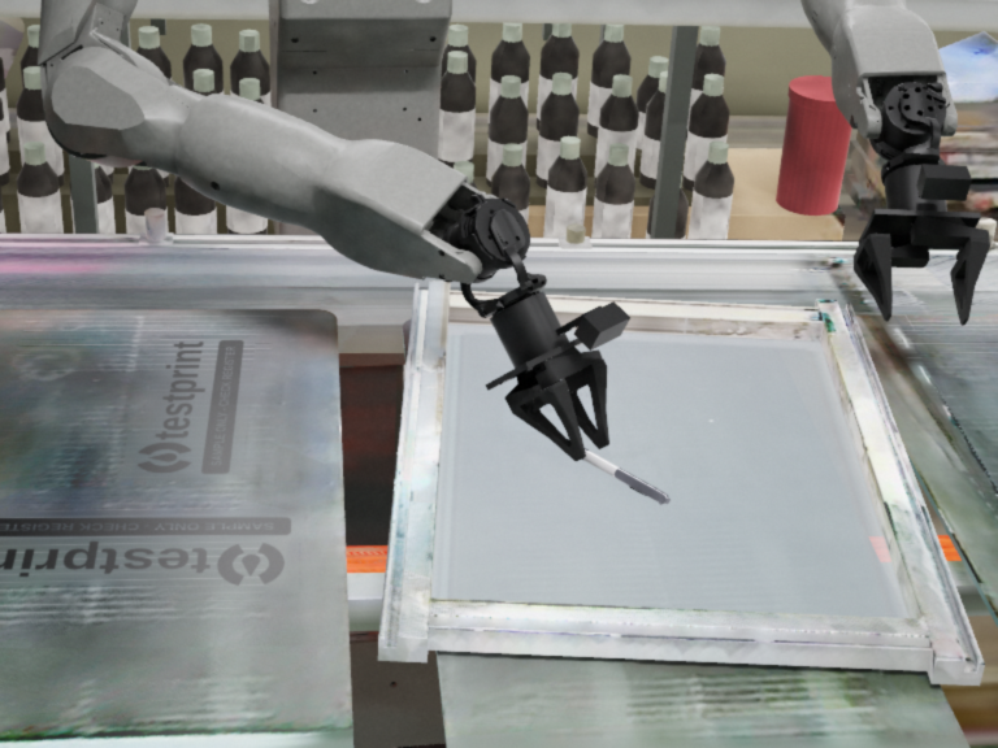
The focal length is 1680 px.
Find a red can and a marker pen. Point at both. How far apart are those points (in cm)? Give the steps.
Red can: pixel (807, 113), depth ≈ 338.2 cm
Marker pen: pixel (621, 473), depth ≈ 153.4 cm
Gap across the image ≈ 79.9 cm
Depth gap = 338.2 - 153.4 = 184.8 cm
Total distance = √(gap across the image² + depth gap²) = √(79.9² + 184.8²) = 201.3 cm
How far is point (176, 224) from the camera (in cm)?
335.1
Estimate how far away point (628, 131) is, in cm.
341.0
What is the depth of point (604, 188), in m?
3.378
